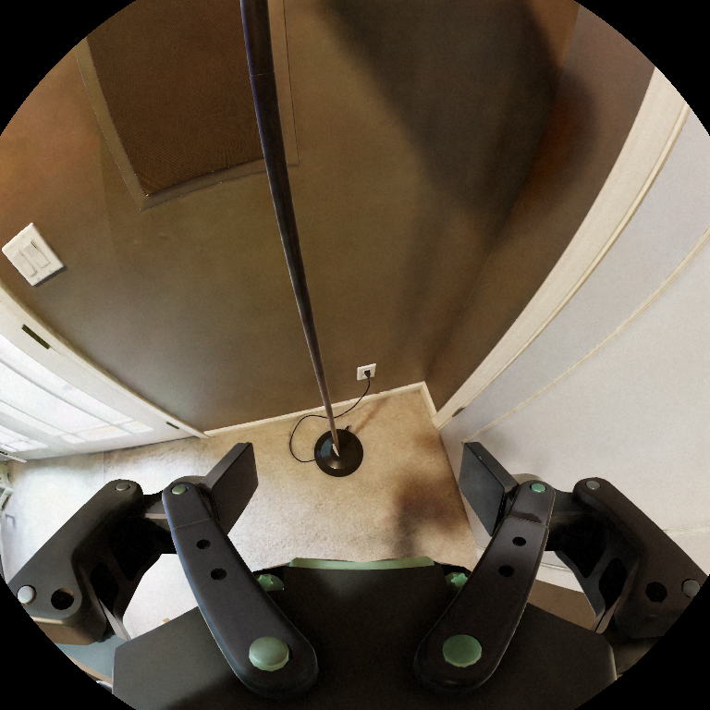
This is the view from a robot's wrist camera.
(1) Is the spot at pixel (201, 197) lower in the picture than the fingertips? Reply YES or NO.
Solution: NO.
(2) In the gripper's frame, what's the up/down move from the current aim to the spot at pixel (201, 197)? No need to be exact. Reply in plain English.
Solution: 10 inches up.
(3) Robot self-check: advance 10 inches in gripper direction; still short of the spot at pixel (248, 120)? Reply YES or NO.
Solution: NO
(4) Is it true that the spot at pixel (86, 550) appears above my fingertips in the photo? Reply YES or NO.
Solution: NO.
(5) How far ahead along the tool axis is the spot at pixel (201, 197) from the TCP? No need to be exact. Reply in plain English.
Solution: About 10 inches.
